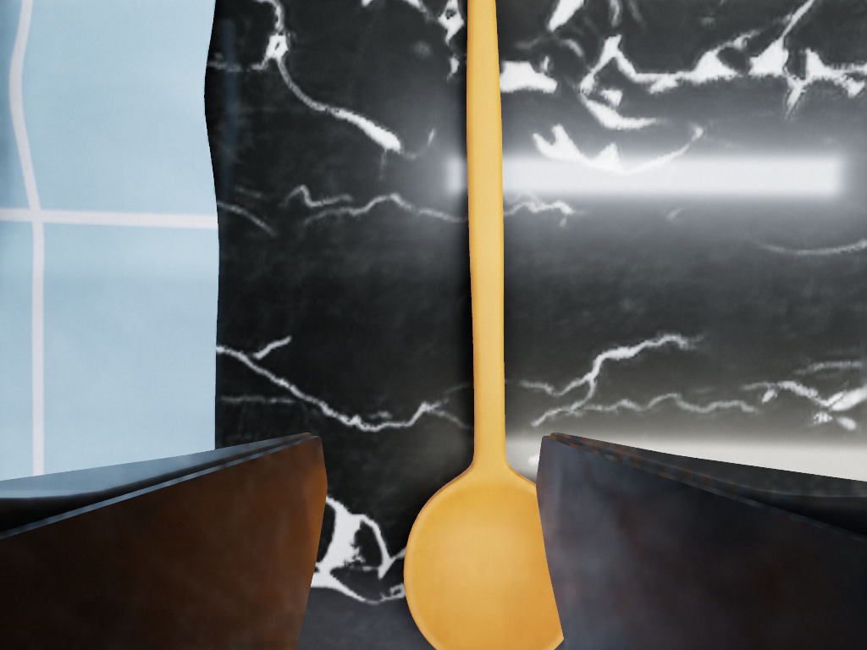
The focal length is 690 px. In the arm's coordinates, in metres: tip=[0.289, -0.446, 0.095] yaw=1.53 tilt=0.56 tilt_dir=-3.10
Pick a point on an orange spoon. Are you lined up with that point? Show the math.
Orange spoon: pixel (461, 537)
Spot straight below the gripper: (447, 383)
Gap right in the image ≈ 0.004 m
Gap up in the image ≈ -0.038 m
Image right, in the arm's axes = (cos(yaw), sin(yaw)) = (cos(1.53), sin(1.53)) = (0.041, 0.999)
Image up, in the arm's axes = (-sin(yaw), cos(yaw)) = (-0.999, 0.041)
Move = gap right * image right + gap up * image up = 0.004 * (0.041, 0.999) + (-0.038) * (-0.999, 0.041) = (0.038, 0.002) m
New position = tip + move = (0.289, -0.446) + (0.038, 0.002) = (0.327, -0.444) m
Length of the move = sqrt(0.038^2 + 0.002^2) = 0.038 m
Lined up (within 0.02 m)? 0.038 >= 0.02, so no
